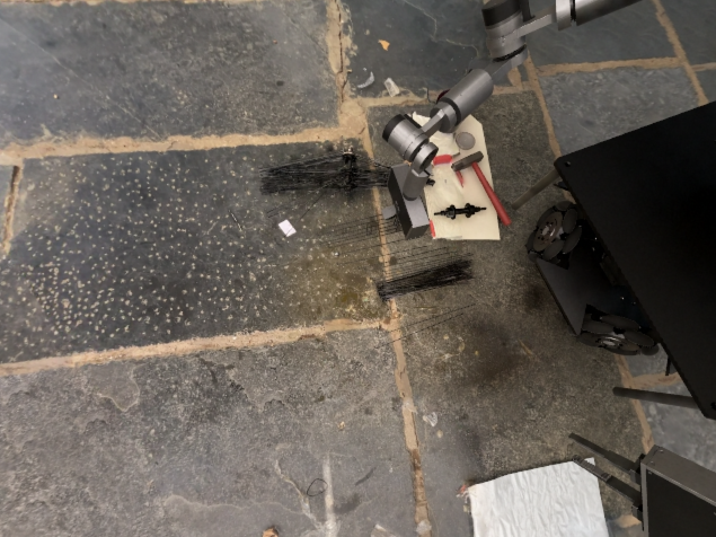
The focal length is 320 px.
The black spokes at (350, 187) appears at a camera distance of 90.6 cm.
Between point (462, 440) and the red handled hammer at (495, 202), the one that comes first in depth is point (462, 440).
The range from the camera to the laced hub at (348, 156) is 88.1 cm.
The distance between the lens and point (540, 455) is 78.8 cm.
From the viewpoint of this photo, point (629, 522) is 76.3 cm away.
